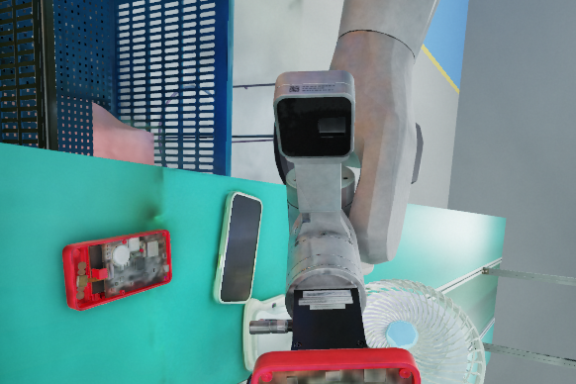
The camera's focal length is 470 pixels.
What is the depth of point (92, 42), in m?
1.238
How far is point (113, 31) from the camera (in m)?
1.288
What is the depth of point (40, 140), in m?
0.783
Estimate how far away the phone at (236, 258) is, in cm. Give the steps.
Actual size ≈ 15.2 cm
Opposite edges: (230, 303), (245, 193)
Apparent size = √((245 - 230)² + (303 - 193)²) = 111 px
Depth = focal length × actual size / apparent size = 470 × 15.2 / 111 = 64.4 cm
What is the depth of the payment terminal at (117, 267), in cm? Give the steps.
Actual size ≈ 6.5 cm
Opposite edges: (112, 236), (123, 297)
Apparent size = √((123 - 112)² + (297 - 236)²) = 62 px
Depth = focal length × actual size / apparent size = 470 × 6.5 / 62 = 49.3 cm
